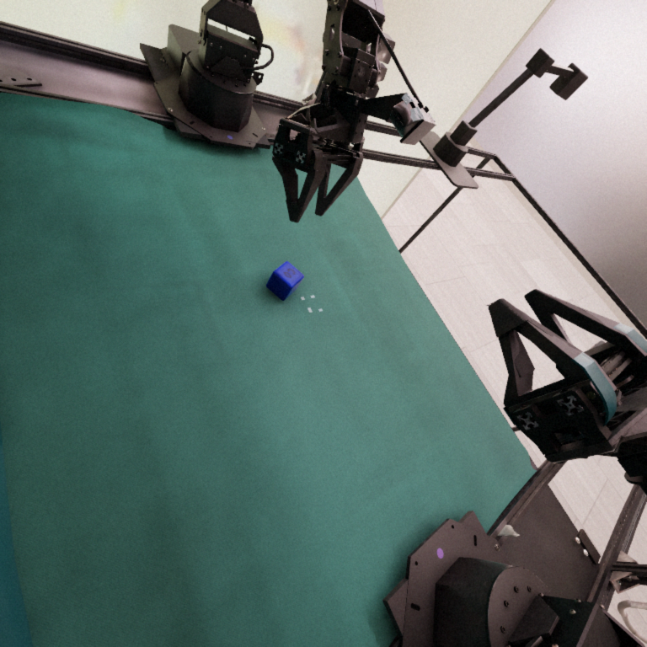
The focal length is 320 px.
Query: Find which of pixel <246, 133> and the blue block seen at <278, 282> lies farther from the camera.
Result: pixel <246, 133>
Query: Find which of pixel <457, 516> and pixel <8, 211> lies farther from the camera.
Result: pixel <457, 516>
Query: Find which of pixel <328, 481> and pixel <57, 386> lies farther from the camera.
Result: pixel <328, 481>
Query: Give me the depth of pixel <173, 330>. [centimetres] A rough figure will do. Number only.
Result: 42
